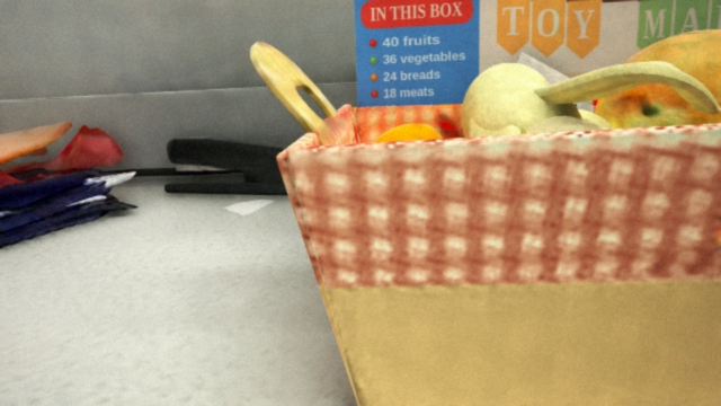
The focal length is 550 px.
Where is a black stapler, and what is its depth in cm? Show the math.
Pixel: (260, 177)
Edge pixels: (226, 193), (227, 138)
Size in the image = sqrt((227 - 226)**2 + (193 - 138)**2) = 55 px
Real size ~ 5.5 cm
Distance from the camera = focal length * real size / size in the image = 550 * 5.5 / 55 = 55.0 cm
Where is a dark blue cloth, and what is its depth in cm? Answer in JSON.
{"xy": [54, 202], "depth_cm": 48.9}
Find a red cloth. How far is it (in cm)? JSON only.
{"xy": [90, 140], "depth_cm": 56.8}
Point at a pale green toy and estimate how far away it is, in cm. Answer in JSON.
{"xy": [509, 88], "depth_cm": 24.8}
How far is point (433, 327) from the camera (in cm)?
17.2
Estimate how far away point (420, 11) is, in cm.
31.3
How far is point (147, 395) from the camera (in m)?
0.218
